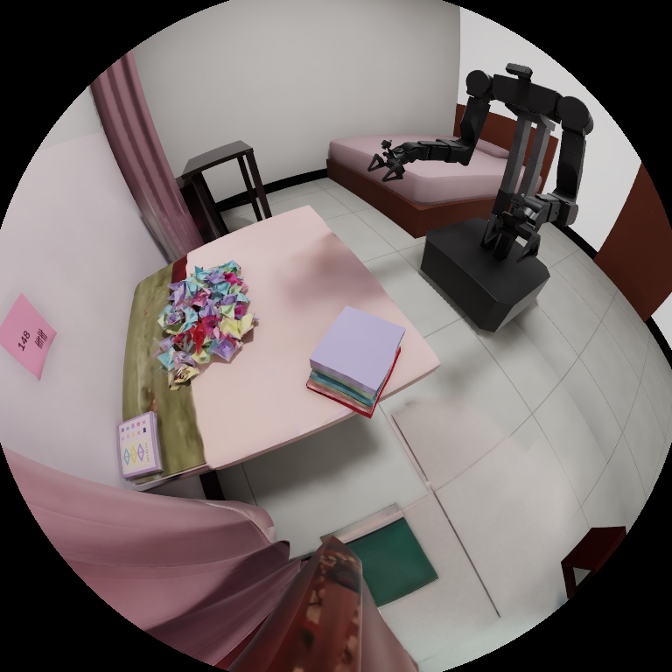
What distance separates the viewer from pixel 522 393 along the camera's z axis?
2.908 ft

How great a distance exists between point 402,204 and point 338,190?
2.968 ft

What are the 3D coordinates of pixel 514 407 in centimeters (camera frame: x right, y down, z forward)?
(81.0, 32.3, 85.8)

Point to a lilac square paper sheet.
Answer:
(372, 353)

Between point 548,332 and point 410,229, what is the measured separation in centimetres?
113.4

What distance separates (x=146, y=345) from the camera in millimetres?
584

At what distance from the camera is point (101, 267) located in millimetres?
528

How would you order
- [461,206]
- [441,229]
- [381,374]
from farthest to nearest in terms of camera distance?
[461,206]
[441,229]
[381,374]

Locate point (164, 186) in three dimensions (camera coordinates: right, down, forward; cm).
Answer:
(-88.6, -77.3, 86.8)

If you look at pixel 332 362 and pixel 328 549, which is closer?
pixel 332 362

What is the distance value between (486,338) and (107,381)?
152.8 centimetres

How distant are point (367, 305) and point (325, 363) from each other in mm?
229

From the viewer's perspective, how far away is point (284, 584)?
14.65 inches

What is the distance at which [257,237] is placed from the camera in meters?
0.81

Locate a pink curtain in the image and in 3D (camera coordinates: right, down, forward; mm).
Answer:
[155, 187], at (-919, -755, 828)

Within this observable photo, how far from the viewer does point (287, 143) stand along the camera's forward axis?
1838mm

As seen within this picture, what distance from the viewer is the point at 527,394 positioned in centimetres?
88.0

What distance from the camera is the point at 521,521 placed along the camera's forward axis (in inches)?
22.54

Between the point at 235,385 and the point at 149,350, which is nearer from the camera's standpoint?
the point at 235,385
